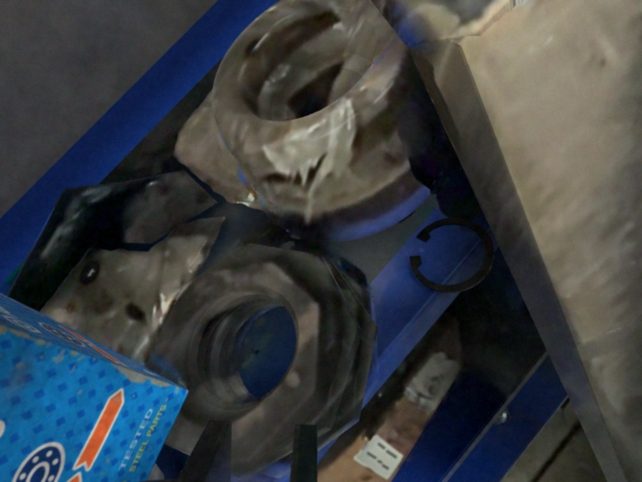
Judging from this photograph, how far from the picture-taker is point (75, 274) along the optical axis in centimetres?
34.7

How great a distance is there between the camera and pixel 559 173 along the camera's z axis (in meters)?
0.230

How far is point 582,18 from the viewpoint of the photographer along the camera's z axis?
7.64 inches

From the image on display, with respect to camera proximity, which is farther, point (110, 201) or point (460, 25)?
point (110, 201)

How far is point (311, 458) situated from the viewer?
13.0 cm

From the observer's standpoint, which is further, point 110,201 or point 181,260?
point 110,201

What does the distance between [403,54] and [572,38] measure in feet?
0.259

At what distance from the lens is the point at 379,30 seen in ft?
0.870

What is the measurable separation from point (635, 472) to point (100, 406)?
1.636 ft

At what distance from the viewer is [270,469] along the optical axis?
238mm

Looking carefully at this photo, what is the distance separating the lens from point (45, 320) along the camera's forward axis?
23.5cm

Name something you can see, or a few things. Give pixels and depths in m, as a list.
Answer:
- dark circlip (455, 288): 0.271 m

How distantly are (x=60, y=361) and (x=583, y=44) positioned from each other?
9.21 inches

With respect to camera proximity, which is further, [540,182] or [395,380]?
[395,380]

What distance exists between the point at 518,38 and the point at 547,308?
6.89 inches

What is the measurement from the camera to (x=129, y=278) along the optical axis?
0.334m

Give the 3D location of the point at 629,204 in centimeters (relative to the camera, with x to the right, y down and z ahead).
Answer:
(16.2, -1.9, 26.5)

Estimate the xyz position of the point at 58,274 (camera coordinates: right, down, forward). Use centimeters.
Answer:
(-19.7, 2.5, 37.9)
